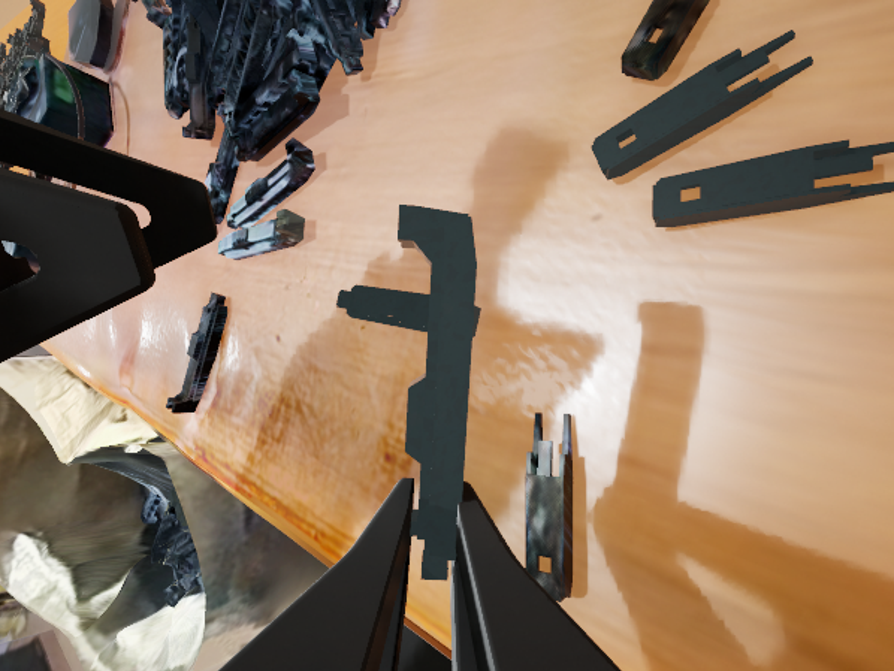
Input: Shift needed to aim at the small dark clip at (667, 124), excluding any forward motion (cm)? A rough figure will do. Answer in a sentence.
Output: The planar move that aligns the end effector with the small dark clip at (667, 124) is 7 cm to the right and 8 cm up.
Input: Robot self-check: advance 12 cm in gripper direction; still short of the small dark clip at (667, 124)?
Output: No.
